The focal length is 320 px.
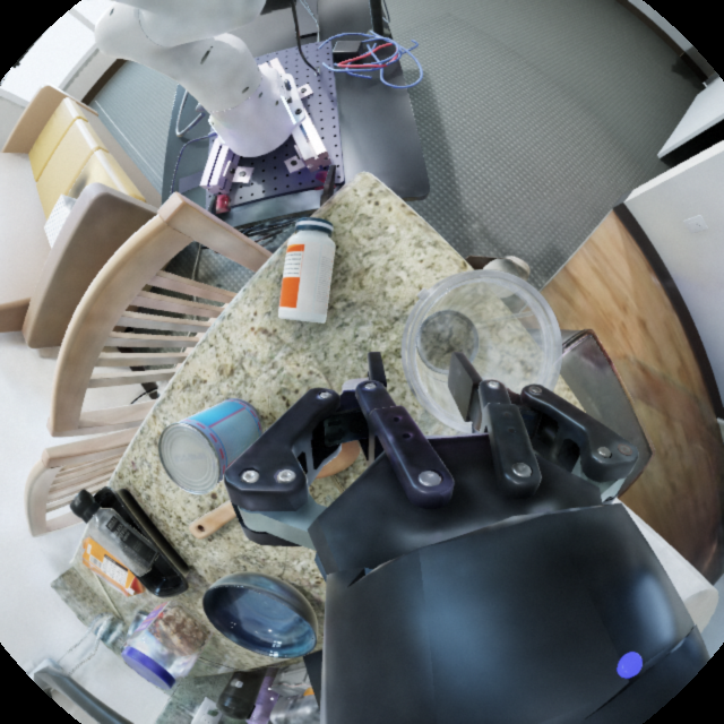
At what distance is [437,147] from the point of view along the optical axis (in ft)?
3.859

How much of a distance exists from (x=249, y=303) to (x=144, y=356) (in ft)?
1.012

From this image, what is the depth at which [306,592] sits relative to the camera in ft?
1.281

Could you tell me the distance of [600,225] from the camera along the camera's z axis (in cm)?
112.4

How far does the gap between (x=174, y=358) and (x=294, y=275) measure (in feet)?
1.426

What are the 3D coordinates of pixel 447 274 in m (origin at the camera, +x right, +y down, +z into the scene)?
(0.092, -0.095, 0.323)

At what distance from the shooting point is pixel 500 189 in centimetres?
116.9

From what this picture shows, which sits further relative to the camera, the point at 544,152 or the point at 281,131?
the point at 544,152

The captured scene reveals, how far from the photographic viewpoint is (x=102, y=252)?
33.98 inches

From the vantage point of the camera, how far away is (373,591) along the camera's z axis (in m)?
0.041

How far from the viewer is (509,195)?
45.94 inches

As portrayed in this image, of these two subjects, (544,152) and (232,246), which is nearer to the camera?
(232,246)

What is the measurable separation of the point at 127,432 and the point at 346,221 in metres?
0.668

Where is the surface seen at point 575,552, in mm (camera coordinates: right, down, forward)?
(29, 26, 31)

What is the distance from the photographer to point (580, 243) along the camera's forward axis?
1.150 m

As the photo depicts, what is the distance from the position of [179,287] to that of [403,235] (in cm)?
33.8

